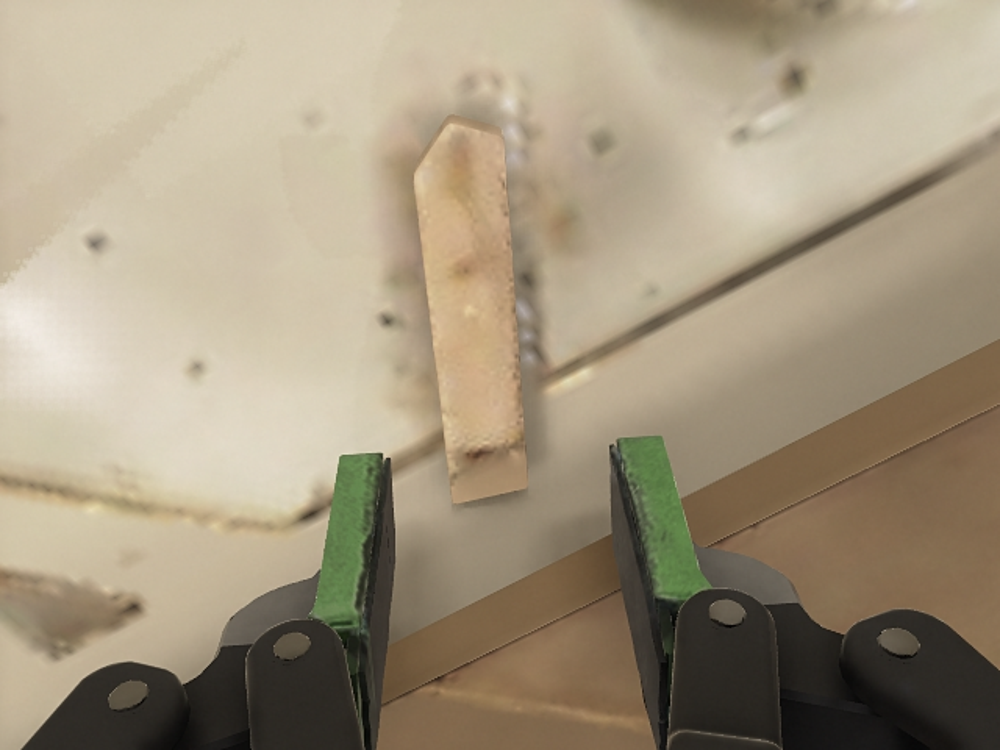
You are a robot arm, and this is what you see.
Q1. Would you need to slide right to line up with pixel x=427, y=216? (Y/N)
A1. N

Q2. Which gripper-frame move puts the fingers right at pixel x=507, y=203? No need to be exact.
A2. 0 inches to the right; 1 inch up; 2 inches forward

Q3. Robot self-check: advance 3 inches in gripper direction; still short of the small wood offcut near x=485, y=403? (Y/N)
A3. N

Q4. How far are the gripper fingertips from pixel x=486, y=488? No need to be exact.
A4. 2 inches

